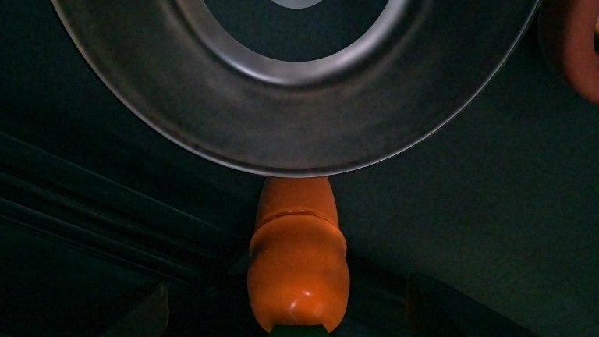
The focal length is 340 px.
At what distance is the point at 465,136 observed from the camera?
0.160 metres

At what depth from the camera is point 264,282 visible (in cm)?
11.4

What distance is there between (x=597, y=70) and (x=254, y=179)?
5.46 inches

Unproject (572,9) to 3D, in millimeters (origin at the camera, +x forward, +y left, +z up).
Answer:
(99, -79, 46)

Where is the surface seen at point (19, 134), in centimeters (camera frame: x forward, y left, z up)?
(16.0, 13.0, 1.6)

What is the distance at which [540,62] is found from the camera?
0.139m

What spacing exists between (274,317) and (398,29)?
0.366 feet

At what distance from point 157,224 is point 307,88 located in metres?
0.119

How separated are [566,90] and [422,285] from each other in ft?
0.399

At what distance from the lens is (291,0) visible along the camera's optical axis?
4.94 inches

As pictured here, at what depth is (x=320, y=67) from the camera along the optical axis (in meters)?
0.140

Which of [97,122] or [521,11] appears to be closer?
[521,11]

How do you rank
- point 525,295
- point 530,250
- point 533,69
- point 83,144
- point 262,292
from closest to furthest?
point 262,292 → point 533,69 → point 83,144 → point 530,250 → point 525,295

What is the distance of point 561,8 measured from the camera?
0.102 m

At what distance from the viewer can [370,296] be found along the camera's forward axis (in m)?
0.193

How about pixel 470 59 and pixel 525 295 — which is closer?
pixel 470 59

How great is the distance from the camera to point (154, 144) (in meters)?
0.160
